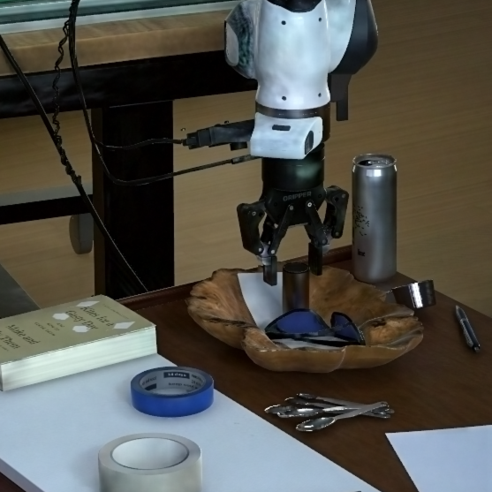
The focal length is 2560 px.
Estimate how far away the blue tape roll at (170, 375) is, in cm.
289.9
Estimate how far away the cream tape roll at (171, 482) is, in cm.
268.3
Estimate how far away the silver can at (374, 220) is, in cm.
325.5
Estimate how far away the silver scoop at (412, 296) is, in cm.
307.2
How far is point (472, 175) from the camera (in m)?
4.964
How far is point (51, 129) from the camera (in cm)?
324.2
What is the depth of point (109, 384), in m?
2.972
